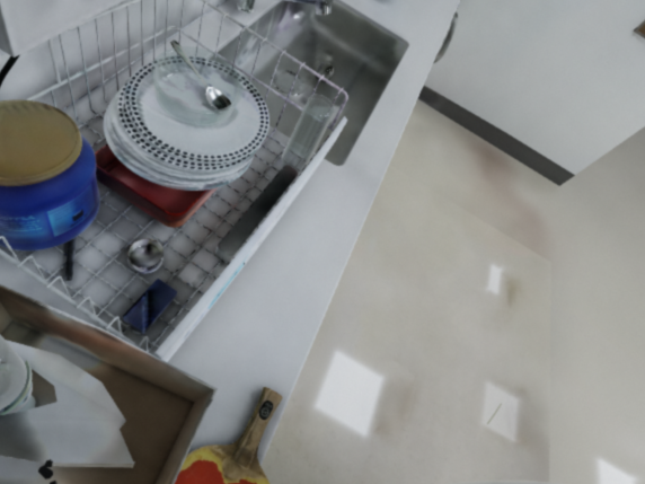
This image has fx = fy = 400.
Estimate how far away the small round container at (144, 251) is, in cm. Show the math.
Physical size: about 5.9 cm
Opposite edges: (145, 238), (145, 273)
Size in pixels = 273 - 238 = 35 px
Depth = focal length * physical size / size in pixels = 400 * 5.9 / 35 = 67.4 cm
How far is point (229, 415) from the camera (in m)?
0.58
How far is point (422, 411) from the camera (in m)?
1.60
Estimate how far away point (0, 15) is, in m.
0.20
